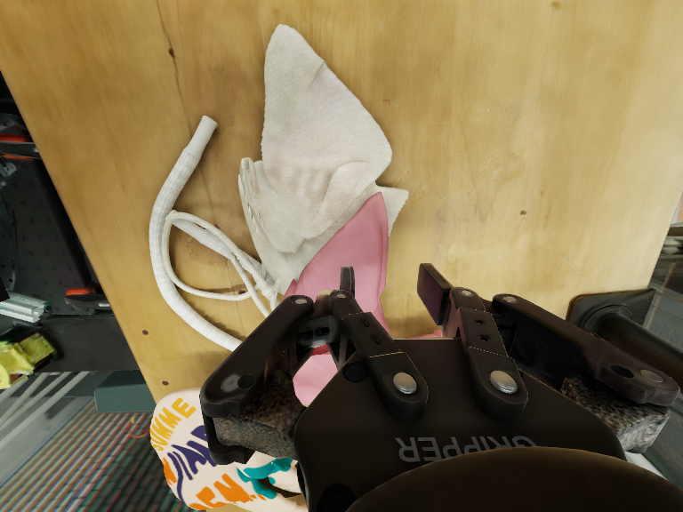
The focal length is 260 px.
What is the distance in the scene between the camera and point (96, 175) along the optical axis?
0.240 m

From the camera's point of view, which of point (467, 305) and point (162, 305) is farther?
point (162, 305)

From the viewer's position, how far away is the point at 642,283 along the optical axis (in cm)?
27.8

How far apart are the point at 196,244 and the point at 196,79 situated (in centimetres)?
14.6

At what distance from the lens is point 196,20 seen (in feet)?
0.652

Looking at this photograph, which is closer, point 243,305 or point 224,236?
point 224,236

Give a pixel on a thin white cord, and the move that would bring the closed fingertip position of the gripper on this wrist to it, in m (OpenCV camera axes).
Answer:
(272, 296), offset (-0.093, 0.023, 0.072)

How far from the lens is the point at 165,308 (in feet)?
0.954

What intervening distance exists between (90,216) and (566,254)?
0.482m

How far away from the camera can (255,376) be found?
0.256 feet

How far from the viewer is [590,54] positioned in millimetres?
206

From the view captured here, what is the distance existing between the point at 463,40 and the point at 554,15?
0.069m

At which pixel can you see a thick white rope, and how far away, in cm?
(162, 208), 23.7 cm

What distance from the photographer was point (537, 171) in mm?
238

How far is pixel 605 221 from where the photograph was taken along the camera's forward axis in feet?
0.835

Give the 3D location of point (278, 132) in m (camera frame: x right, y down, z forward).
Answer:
(-0.051, -0.101, 0.210)

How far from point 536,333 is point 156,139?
304mm

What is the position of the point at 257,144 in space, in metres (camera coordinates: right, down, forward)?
(-0.075, -0.100, 0.230)

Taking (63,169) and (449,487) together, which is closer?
(449,487)
